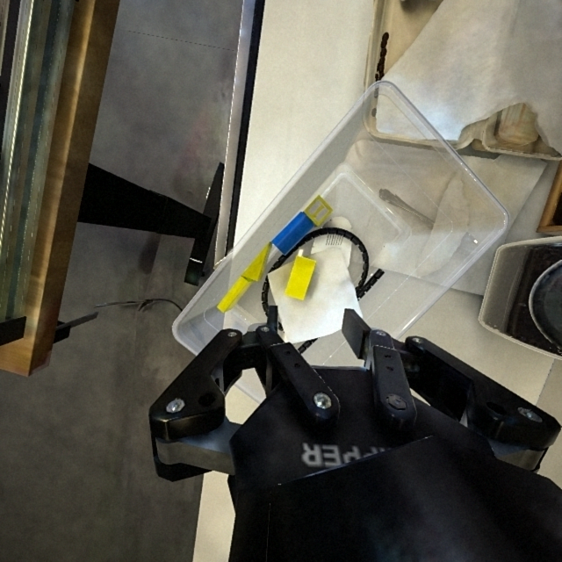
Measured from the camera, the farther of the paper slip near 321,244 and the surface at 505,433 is the paper slip near 321,244.
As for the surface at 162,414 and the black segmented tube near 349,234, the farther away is the black segmented tube near 349,234.
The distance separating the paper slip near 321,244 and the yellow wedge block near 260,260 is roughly 99 millimeters.
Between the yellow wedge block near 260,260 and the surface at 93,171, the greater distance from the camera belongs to the surface at 93,171.
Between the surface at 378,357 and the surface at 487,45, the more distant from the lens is the surface at 487,45.
